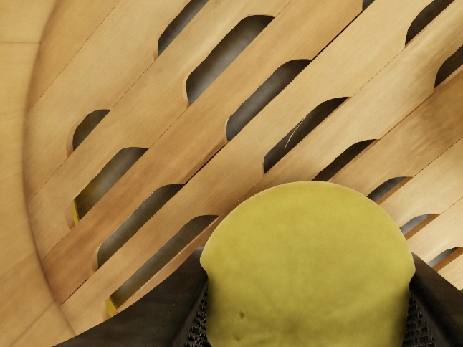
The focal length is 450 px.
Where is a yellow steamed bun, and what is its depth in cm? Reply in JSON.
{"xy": [277, 321], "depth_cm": 9.4}
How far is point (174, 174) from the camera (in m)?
0.128
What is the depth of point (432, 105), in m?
0.117
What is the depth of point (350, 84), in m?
0.117
